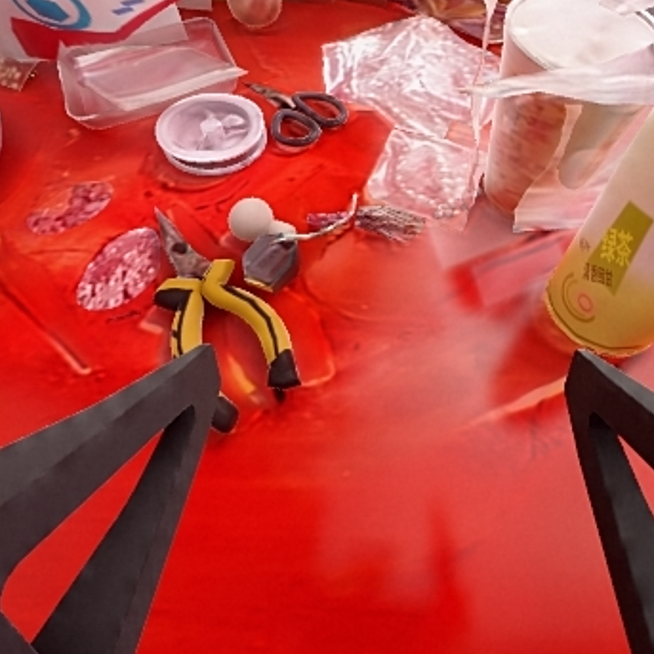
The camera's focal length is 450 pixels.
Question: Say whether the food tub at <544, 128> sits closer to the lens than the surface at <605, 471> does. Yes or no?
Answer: no

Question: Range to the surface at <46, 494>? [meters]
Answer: About 0.074 m from the camera.

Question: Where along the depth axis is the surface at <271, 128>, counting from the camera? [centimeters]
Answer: Roughly 34.4 cm from the viewpoint.

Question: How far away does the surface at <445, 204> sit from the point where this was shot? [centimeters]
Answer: Estimated at 29.9 cm.

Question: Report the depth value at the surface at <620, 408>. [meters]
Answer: Estimated at 0.082 m.

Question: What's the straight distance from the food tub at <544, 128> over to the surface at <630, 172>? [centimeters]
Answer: I get 6.7 cm.

